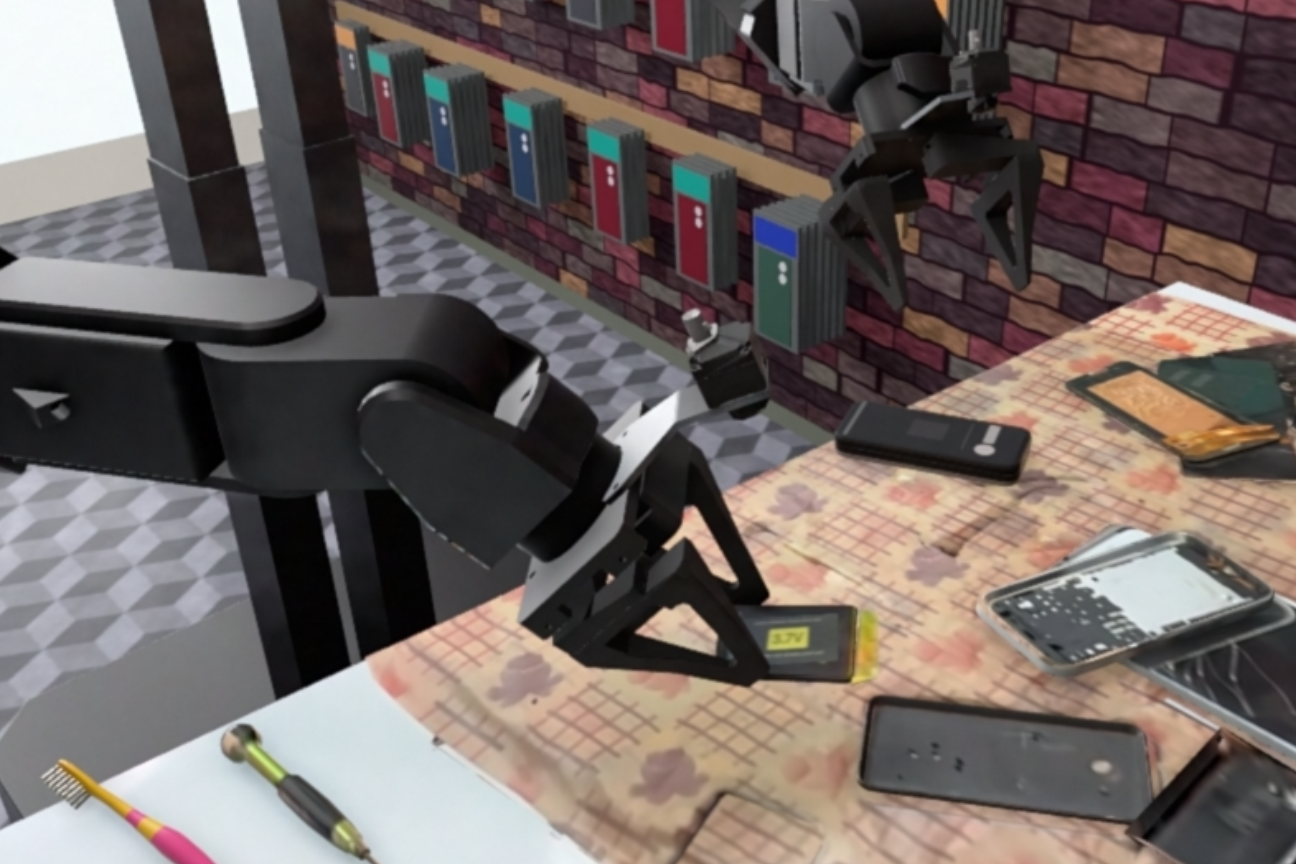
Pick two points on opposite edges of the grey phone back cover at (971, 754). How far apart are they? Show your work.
Actual span ~ 13.3 cm
Opposite edges: (860, 740), (1150, 777)
Span in the image = sqrt((1150 - 860)**2 + (777 - 740)**2) = 292 px
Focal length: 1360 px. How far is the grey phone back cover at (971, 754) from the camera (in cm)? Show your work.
Distance from the camera = focal length * actual span / span in the image = 1360 * 13.3 / 292 = 61.9 cm
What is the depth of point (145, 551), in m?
2.13
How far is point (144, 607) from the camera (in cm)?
200.1
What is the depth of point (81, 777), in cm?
63.5
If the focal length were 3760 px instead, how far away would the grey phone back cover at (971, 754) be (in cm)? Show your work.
Distance from the camera = focal length * actual span / span in the image = 3760 * 13.3 / 292 = 171.3 cm
